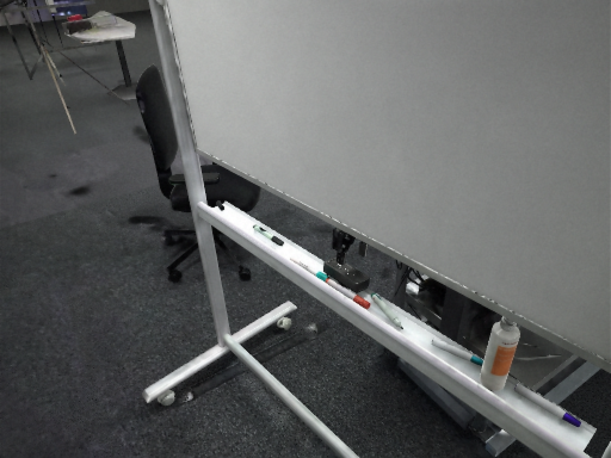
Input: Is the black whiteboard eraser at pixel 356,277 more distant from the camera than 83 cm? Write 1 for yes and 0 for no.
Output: 1
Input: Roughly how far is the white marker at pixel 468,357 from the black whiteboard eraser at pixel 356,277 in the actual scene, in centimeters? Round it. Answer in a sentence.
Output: My estimate is 32 cm.
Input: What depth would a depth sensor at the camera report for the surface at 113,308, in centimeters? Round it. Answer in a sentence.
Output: The depth is 228 cm.
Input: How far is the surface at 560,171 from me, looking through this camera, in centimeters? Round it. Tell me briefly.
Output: 60 cm.
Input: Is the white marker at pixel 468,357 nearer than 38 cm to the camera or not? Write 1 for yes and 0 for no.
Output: 0
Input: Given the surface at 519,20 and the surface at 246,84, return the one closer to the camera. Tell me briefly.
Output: Looks like the surface at 519,20.
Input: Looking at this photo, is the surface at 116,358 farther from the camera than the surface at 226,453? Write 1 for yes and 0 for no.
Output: 1
